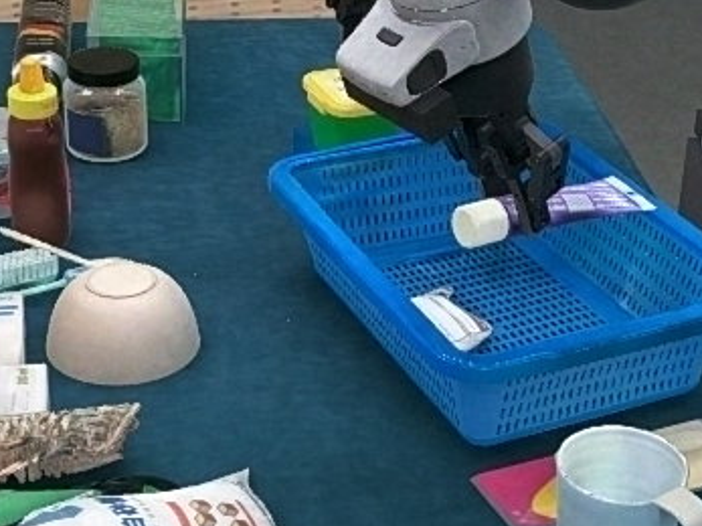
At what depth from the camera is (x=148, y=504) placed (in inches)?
40.31

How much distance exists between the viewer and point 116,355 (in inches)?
47.74

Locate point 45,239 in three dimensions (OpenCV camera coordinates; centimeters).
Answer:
(-25.9, -2.0, 138.7)

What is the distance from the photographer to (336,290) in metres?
1.321

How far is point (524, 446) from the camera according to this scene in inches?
45.78

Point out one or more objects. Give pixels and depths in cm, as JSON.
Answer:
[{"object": "brown bottle", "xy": [41, 160], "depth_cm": 135.4}, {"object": "blue basket", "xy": [498, 383], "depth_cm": 107.7}]

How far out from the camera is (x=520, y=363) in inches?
42.38

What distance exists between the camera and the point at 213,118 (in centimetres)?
165.1

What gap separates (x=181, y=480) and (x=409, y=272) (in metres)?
0.341

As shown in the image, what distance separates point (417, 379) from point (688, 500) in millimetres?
309

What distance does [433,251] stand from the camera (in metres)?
1.404

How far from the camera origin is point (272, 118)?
1.655 meters

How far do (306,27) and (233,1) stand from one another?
1.479 ft

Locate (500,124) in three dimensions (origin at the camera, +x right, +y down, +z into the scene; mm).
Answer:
(101, -93, 1083)
